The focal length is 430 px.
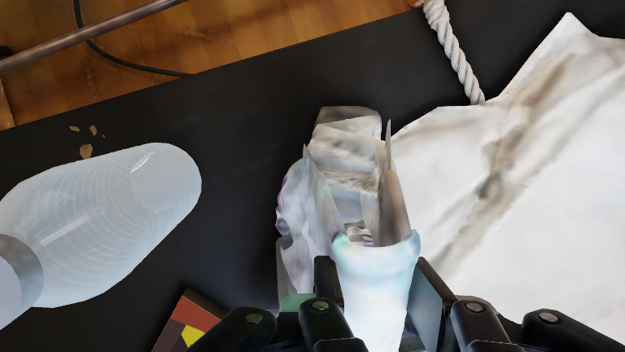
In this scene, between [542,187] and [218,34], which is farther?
[218,34]

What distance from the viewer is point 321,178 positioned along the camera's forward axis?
194mm

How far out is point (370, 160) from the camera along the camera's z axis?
0.258m

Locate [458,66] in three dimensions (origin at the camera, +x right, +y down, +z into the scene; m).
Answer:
(0.108, -0.081, 0.316)

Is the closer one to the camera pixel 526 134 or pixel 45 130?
pixel 526 134

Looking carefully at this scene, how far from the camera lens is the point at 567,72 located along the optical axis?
0.992 ft

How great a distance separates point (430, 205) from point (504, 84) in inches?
4.57

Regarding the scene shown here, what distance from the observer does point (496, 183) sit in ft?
0.962

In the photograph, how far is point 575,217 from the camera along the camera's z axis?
11.36 inches

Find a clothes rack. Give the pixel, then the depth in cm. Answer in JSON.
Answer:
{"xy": [150, 7], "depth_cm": 62.9}

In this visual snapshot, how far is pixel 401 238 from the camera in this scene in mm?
164

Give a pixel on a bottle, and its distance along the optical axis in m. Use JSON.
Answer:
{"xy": [122, 201], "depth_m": 0.185}

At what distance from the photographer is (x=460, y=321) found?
11.5 centimetres

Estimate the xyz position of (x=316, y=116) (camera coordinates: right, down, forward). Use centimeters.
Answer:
(0.3, -4.5, 32.6)

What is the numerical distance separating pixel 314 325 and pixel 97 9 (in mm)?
792

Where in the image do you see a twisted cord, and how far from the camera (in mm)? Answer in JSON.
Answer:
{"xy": [440, 19], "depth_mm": 305}

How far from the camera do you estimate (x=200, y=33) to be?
74.4 centimetres

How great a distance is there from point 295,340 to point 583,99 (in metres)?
0.275

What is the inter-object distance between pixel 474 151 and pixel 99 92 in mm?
681

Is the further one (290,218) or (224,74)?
(224,74)
